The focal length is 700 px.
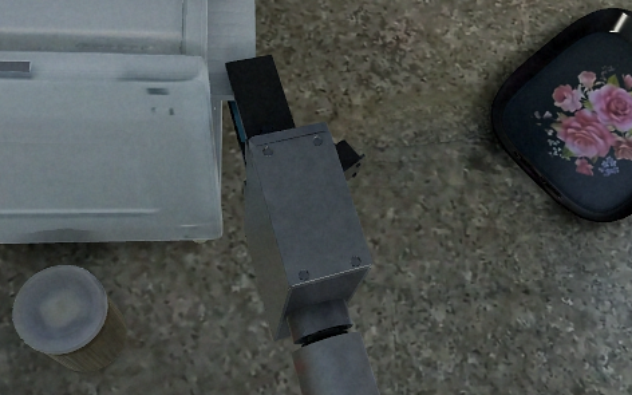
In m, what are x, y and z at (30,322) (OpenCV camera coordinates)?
(-0.219, 0.095, 0.557)

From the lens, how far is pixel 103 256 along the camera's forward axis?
2.314 feet

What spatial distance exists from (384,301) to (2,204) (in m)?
0.36

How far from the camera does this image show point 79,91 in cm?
41.4

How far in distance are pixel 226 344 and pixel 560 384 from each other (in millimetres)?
333

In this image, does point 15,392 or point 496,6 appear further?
point 496,6

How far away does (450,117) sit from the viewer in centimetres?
79.8

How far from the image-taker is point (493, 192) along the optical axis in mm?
768

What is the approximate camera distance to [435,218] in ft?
2.46

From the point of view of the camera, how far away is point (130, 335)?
680 millimetres

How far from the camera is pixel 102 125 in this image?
0.45 metres

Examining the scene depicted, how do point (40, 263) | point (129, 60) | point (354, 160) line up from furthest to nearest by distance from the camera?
point (40, 263), point (354, 160), point (129, 60)

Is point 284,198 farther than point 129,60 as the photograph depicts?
No

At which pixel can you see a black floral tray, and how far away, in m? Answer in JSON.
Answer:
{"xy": [615, 129], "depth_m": 0.808}

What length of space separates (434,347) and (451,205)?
155mm

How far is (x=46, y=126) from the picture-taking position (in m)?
0.45

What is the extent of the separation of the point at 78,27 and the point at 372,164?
0.40m

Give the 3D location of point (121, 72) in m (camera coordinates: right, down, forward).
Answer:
(-0.110, -0.071, 0.403)
